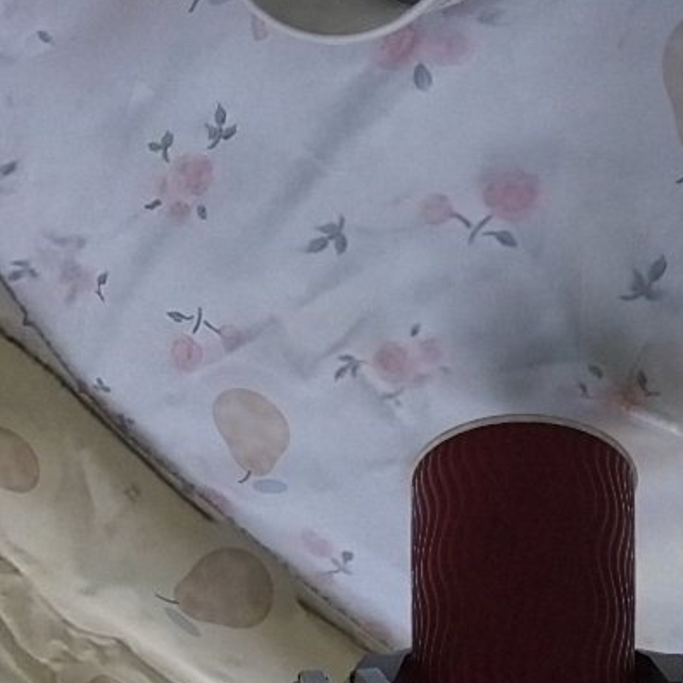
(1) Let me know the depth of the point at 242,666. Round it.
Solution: 37cm
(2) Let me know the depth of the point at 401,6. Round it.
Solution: 20cm
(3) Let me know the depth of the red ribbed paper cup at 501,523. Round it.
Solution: 18cm
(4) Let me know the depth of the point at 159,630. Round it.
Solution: 38cm
